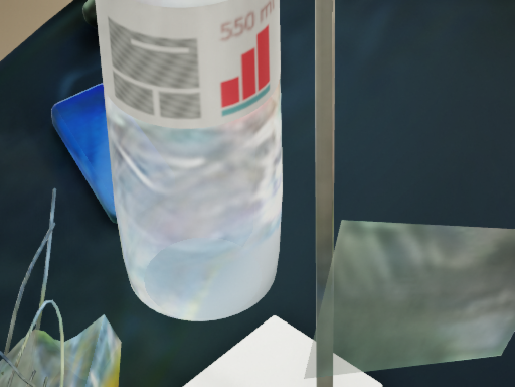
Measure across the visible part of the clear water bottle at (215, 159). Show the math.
Physical size ≈ 6.4 cm
Opposite edges: (110, 161), (281, 158)
Apparent size = √((281 - 110)² + (161 - 158)²) = 171 px
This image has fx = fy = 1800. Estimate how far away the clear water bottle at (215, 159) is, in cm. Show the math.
Depth = focal length · physical size / apparent size = 1800 · 6.4 / 171 = 67.4 cm
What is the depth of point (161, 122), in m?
0.642
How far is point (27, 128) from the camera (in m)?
0.812
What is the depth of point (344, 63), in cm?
84.4
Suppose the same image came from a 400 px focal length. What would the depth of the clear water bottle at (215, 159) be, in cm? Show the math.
Depth = focal length · physical size / apparent size = 400 · 6.4 / 171 = 15.0 cm
